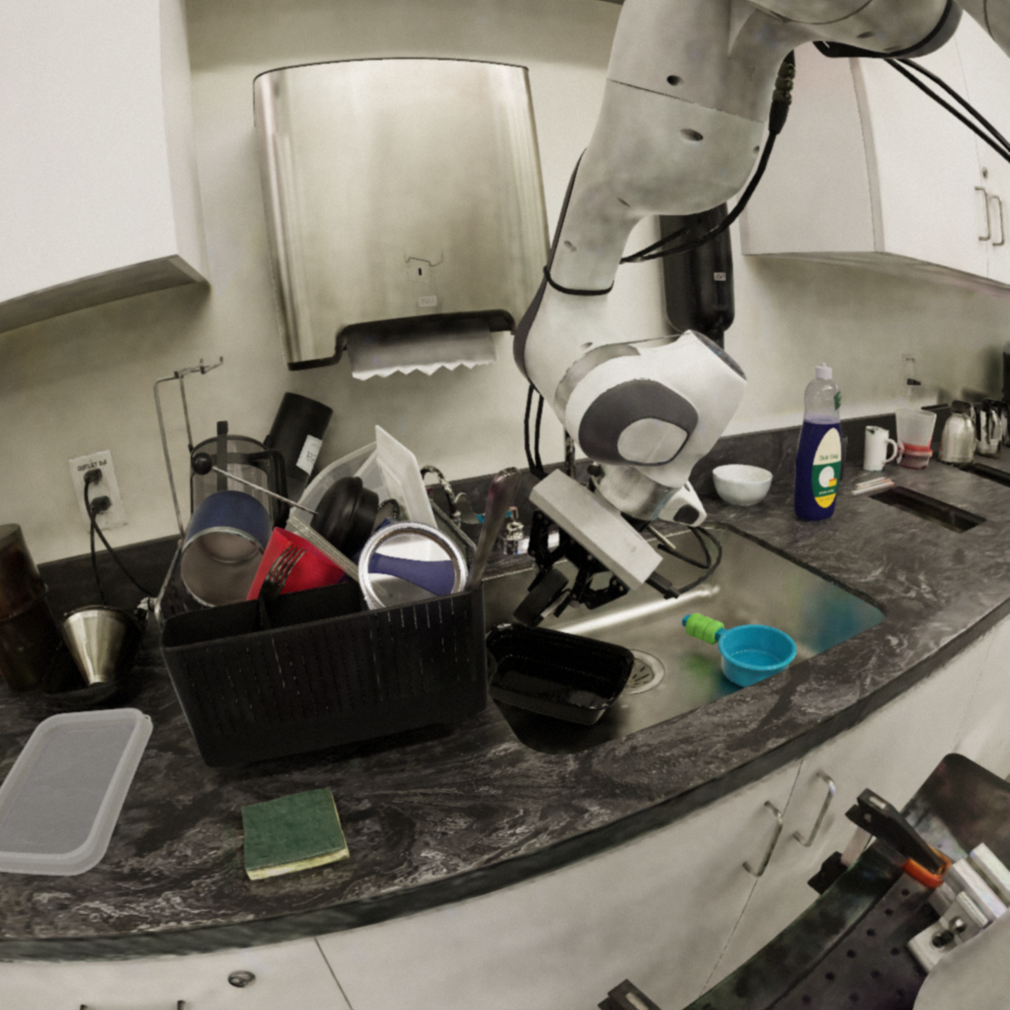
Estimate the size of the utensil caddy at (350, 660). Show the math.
True size ≈ 25.3 cm
Edge pixels: (176, 693), (485, 635)
Size in pixels = √((485 − 176)² + (693 − 635)²) = 314 px
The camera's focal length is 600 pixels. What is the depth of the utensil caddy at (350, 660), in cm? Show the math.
Depth = focal length × true size ÷ size in pixels = 600 × 25.3 ÷ 314 = 48.3 cm
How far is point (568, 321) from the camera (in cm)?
48.8
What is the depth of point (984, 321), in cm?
123.4
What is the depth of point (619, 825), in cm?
41.7
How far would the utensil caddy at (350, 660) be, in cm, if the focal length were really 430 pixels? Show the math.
Depth = focal length × true size ÷ size in pixels = 430 × 25.3 ÷ 314 = 34.6 cm
